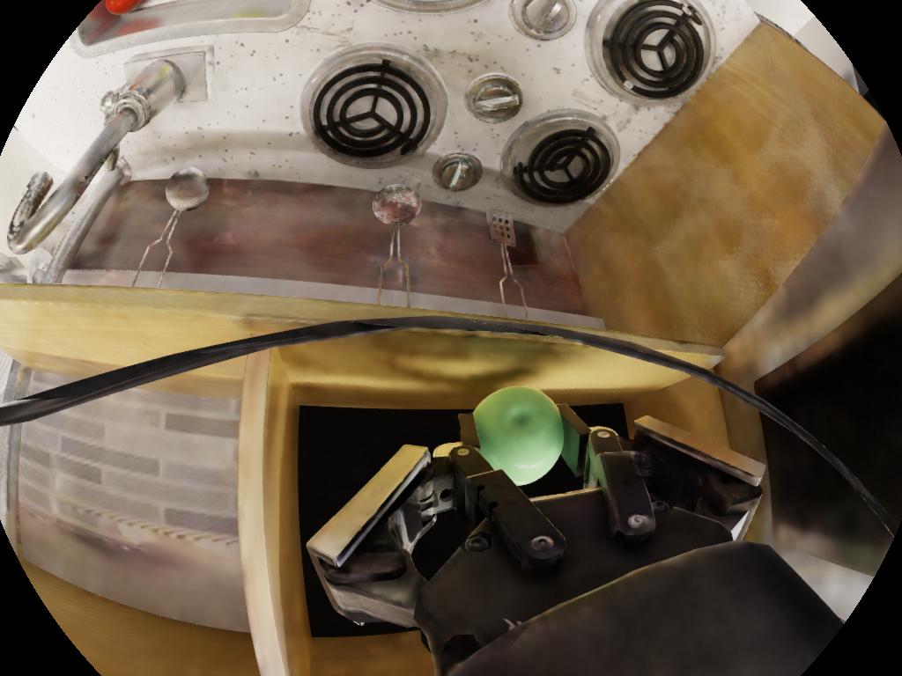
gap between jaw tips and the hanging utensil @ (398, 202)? 20.8 centimeters
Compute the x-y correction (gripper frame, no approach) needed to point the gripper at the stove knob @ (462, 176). 1.6 centimeters left / 17.4 centimeters up
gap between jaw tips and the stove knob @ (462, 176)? 25.5 centimeters
